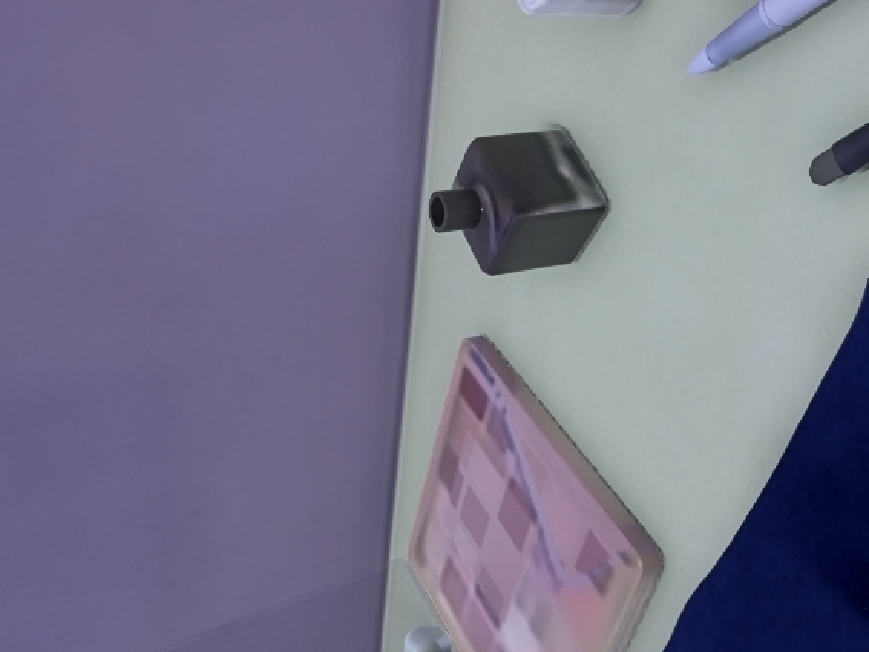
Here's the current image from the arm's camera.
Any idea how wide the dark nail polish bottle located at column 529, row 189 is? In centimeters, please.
4.2

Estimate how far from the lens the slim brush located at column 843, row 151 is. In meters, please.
0.183

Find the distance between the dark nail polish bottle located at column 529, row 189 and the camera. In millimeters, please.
253

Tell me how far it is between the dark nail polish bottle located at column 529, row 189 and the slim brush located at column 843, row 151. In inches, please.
3.4

